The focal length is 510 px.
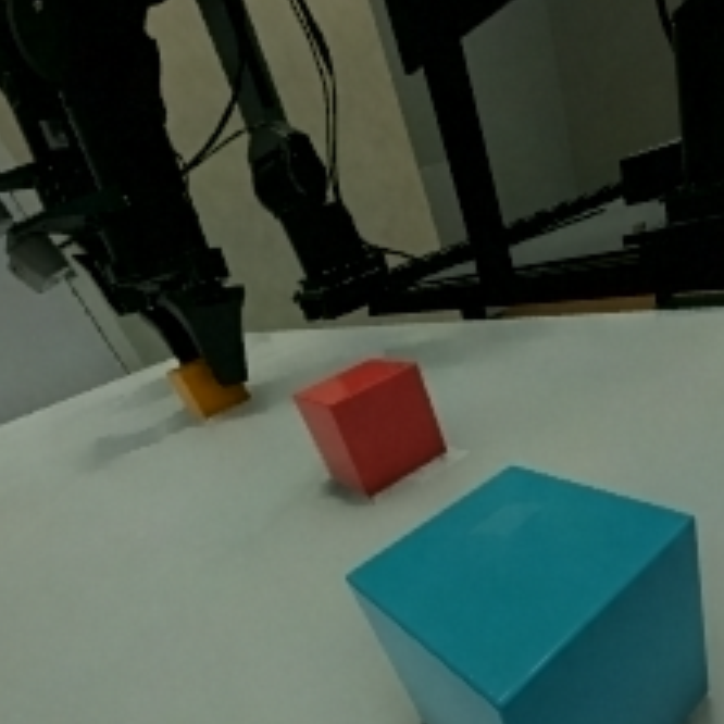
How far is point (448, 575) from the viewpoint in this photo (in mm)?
69

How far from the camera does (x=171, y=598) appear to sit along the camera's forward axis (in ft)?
0.593

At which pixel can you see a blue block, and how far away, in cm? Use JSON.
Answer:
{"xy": [536, 650], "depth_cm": 4.9}

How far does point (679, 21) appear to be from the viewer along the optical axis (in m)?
0.312

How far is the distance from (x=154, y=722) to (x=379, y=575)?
0.298 feet

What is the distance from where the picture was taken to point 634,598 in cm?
5.4

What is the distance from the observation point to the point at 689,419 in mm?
158

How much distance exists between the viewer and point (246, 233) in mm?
1819

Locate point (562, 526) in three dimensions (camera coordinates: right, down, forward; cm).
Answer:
(3.2, 2.7, 6.9)

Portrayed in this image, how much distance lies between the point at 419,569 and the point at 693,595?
0.043 m

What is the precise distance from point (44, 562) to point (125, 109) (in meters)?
0.306

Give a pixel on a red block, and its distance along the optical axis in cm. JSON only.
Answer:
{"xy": [379, 445], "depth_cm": 19.6}

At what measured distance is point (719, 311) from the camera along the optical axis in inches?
9.84

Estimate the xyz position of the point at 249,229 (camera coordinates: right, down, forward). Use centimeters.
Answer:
(-27.9, -31.8, 182.3)

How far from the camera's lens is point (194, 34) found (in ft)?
5.860
